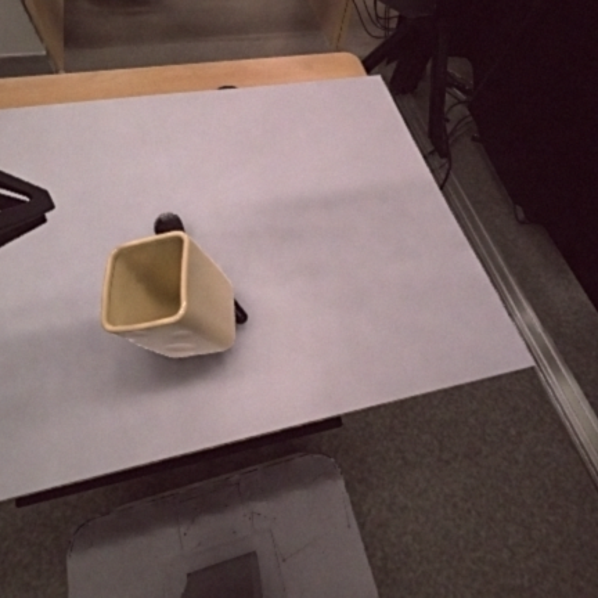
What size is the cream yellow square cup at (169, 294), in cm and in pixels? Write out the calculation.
Real span ≈ 12.0 cm
Endpoints: (102, 294), (233, 294)
Span in pixels = 233 − 102 = 131 px
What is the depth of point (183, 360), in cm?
37.2
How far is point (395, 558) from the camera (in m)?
0.840
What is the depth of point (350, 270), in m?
0.431
